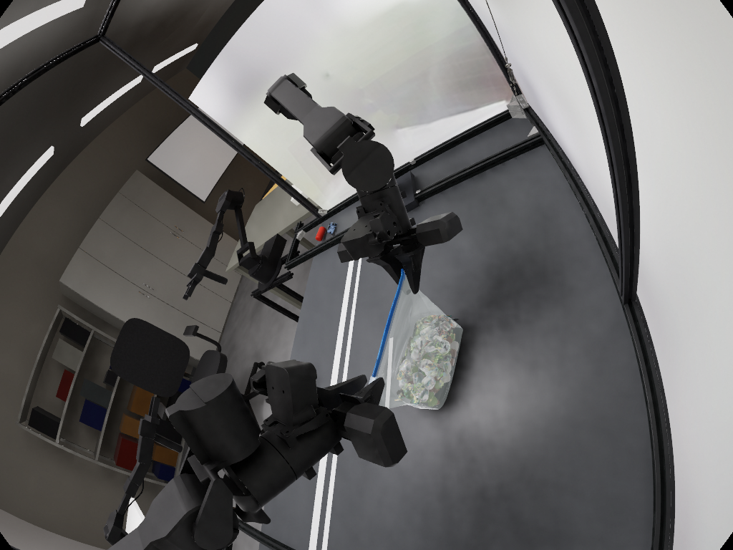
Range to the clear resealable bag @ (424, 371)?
417 millimeters
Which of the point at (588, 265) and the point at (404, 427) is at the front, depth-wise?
The point at (588, 265)
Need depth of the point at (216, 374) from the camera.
243 millimeters
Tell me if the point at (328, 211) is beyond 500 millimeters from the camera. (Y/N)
Y
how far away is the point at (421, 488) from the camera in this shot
383 millimeters
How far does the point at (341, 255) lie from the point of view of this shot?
466 millimeters
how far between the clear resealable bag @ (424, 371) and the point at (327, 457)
293 millimeters
